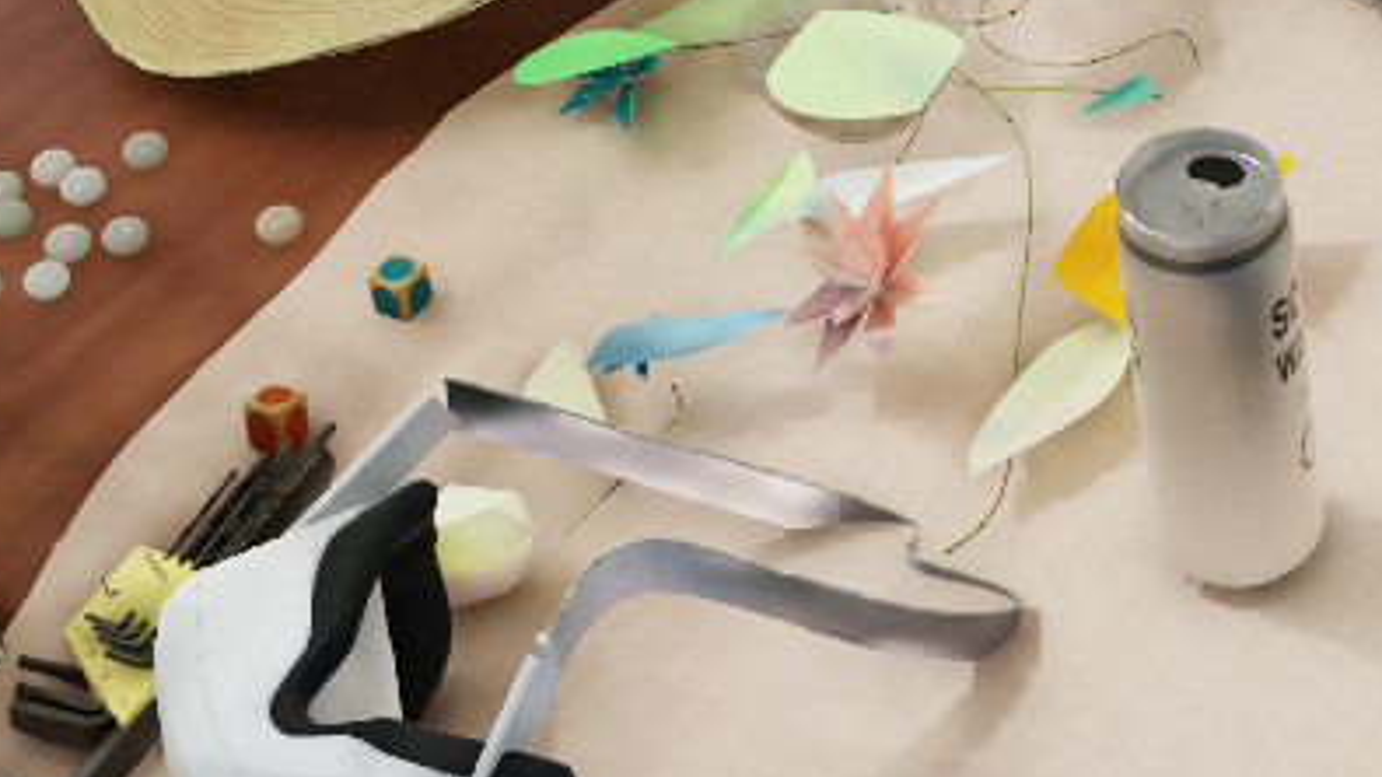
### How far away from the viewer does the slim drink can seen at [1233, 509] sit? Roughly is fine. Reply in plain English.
Approximately 1.6m.

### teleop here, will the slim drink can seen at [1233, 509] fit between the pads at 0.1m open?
yes

